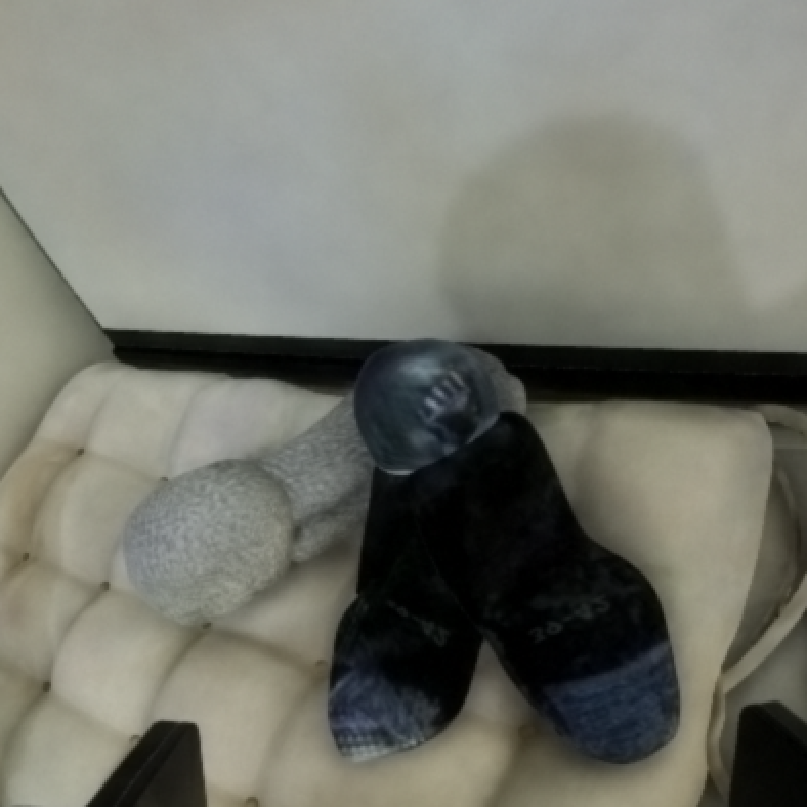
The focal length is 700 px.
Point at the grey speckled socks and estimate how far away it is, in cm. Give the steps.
Location: (304, 496)
Edge pixels: (228, 459), (283, 575)
Size in the image = sqrt((283 - 228)**2 + (575 - 459)**2) = 128 px
Real size ~ 5.2 cm
Distance = focal length * real size / size in the image = 700 * 5.2 / 128 = 28.4 cm
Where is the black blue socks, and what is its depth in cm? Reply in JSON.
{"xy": [568, 607], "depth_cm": 20.5}
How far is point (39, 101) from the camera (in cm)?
30.8
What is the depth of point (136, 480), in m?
0.36
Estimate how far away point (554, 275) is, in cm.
27.7
